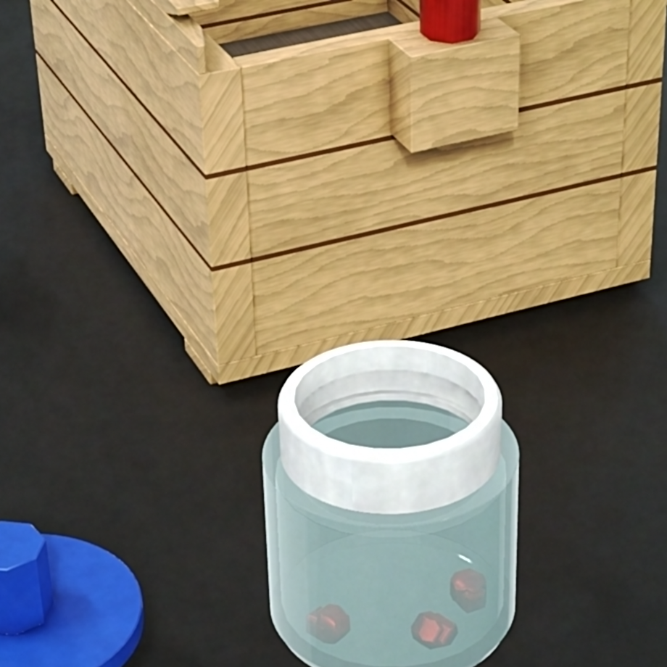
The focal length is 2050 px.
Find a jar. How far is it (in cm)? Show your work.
Pixel: (366, 556)
Opposite edges: (265, 514), (516, 514)
Size in pixels = 516 - 265 = 251 px
Physical size ~ 5.3 cm
Depth = focal length * physical size / size in pixels = 2050 * 5.3 / 251 = 43.3 cm
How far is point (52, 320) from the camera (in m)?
0.580
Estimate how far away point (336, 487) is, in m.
0.420
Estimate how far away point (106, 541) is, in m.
0.490
